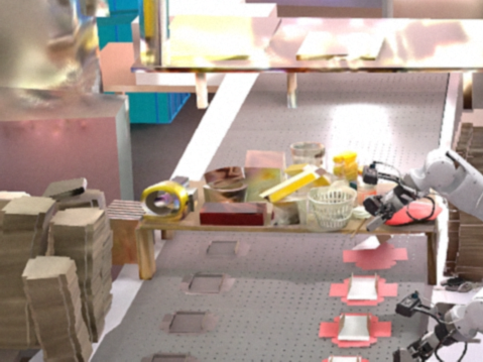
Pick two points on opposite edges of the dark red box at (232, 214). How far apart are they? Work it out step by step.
Actual span ≈ 19.4 cm
Edges: (199, 214), (267, 214)
Span in pixels = 267 − 199 = 68 px
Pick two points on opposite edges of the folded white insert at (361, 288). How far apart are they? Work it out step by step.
Actual span ≈ 19.2 cm
Edges: (329, 288), (397, 288)
Span in pixels = 397 − 329 = 68 px
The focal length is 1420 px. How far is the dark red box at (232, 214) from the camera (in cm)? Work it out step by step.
Distance = focal length × actual span / span in pixels = 1420 × 19.4 / 68 = 405.1 cm
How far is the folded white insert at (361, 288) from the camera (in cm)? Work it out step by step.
Distance = focal length × actual span / span in pixels = 1420 × 19.2 / 68 = 400.9 cm
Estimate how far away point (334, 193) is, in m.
4.136
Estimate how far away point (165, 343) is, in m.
3.783
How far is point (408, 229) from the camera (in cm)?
399.9
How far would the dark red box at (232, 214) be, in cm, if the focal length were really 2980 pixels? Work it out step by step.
Distance = focal length × actual span / span in pixels = 2980 × 19.4 / 68 = 850.2 cm
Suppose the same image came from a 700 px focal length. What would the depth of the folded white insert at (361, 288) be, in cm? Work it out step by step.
Distance = focal length × actual span / span in pixels = 700 × 19.2 / 68 = 197.6 cm
